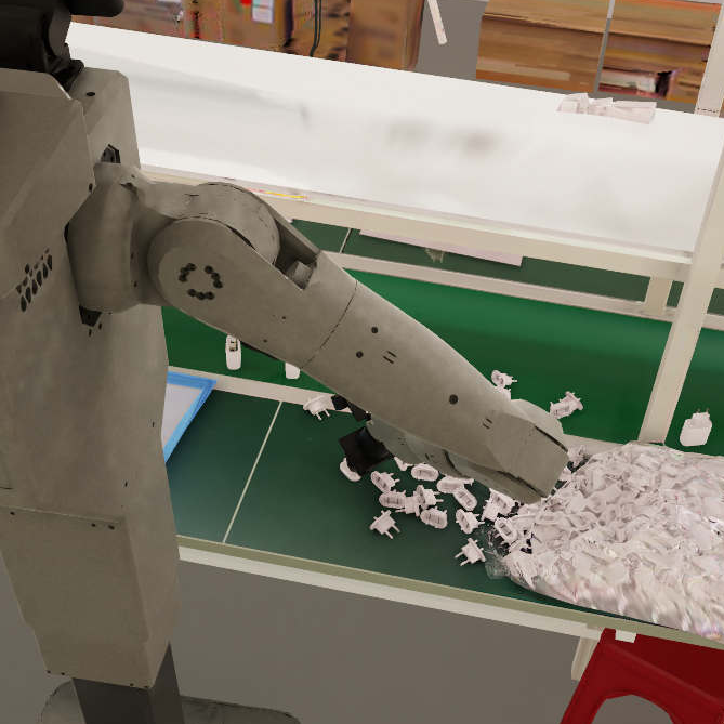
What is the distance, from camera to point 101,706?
170.6 centimetres

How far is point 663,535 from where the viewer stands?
5.490 ft

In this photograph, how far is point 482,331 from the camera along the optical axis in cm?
222.6

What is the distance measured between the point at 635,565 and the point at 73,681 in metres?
0.878

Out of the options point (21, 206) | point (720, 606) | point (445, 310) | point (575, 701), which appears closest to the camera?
point (21, 206)

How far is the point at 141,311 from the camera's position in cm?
131.8

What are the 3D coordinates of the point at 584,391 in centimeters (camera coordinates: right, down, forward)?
(43.3, 5.7, 209.9)

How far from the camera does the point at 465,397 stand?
1167 millimetres

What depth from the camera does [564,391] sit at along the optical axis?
2.097m

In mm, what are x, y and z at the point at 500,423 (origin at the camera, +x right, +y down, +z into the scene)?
(152, 68, 1192)

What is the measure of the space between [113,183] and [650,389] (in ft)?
4.318

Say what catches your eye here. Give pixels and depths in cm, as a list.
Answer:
- clear plastic bag (706, 560): 164.3 cm
- red stool (692, 679): 192.8 cm

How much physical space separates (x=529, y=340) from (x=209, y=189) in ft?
3.929

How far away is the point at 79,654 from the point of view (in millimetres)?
1580

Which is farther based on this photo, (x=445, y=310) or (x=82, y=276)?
(x=445, y=310)

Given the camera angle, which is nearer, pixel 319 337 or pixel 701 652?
pixel 319 337

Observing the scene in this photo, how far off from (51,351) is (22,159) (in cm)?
22.8

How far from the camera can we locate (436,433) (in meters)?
1.178
